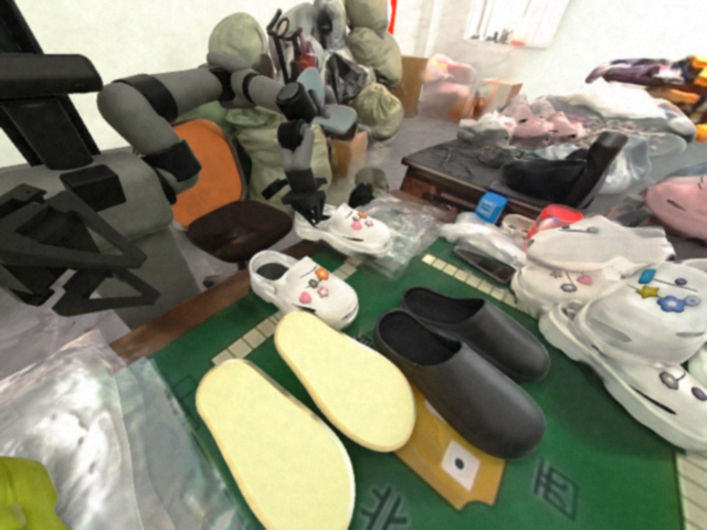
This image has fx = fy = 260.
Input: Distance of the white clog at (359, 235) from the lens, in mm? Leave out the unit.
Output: 588
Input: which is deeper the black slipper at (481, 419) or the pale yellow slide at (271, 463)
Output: black slipper
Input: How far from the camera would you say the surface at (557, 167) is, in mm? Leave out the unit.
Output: 783
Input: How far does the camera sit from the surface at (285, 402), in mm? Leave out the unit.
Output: 359
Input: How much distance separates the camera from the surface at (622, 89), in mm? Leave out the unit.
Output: 1449
